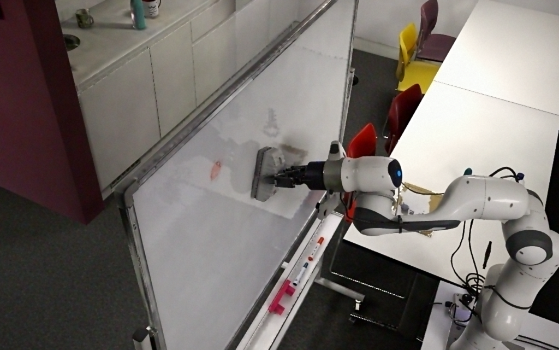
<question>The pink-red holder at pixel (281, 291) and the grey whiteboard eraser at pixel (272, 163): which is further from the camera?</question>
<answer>The pink-red holder.</answer>
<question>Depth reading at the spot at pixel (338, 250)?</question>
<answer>3.11 m.</answer>
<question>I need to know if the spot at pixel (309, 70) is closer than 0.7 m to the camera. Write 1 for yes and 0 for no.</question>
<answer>0</answer>
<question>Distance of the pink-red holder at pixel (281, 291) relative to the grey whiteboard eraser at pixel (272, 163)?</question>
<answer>0.80 m.</answer>
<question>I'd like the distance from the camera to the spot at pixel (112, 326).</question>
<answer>2.66 m.</answer>
